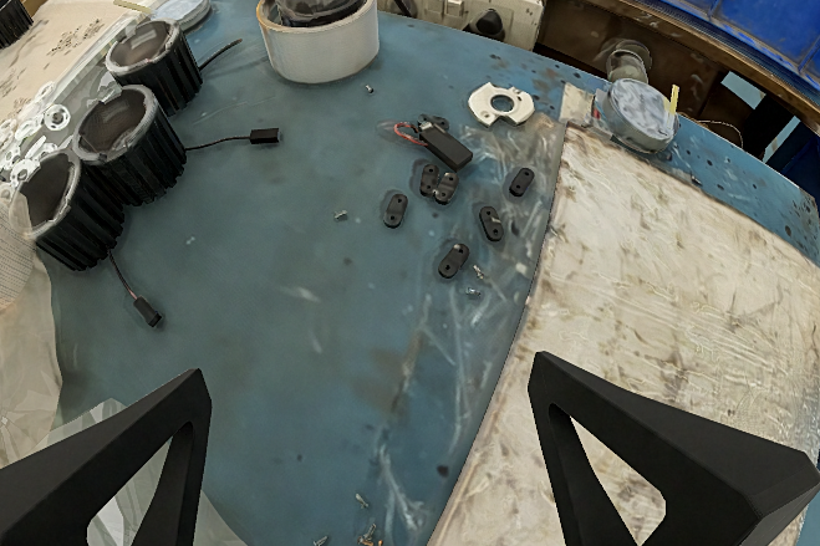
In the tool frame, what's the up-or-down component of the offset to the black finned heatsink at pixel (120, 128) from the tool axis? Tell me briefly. Around 0.047 m up, I think.
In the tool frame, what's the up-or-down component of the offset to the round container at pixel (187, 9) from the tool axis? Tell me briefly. Around 0.142 m up, I think.
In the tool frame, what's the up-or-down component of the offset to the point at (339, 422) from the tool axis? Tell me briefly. Around 0.080 m down, I think.
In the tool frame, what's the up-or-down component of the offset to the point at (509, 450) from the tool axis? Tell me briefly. Around 0.085 m down, I think.
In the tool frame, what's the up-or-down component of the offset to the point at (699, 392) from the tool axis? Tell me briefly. Around 0.069 m down, I think.
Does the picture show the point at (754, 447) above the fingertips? No.
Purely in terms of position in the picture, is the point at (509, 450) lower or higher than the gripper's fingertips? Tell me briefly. In the picture, the point at (509, 450) appears lower than the gripper's fingertips.
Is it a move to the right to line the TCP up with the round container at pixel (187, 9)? no
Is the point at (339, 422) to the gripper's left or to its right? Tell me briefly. Left.
